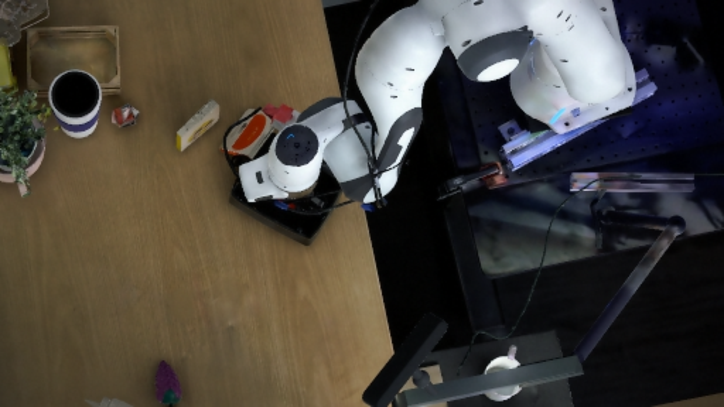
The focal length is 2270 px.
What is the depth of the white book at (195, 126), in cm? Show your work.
Physical span ≈ 10.6 cm
Edge pixels: (176, 144), (219, 105)
Apparent span = √((219 - 176)² + (144 - 105)²) = 58 px
Depth = focal length · physical span / apparent span = 2270 · 10.6 / 58 = 414.9 cm
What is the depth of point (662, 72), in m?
4.110
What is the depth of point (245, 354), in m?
3.934
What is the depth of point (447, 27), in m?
3.414
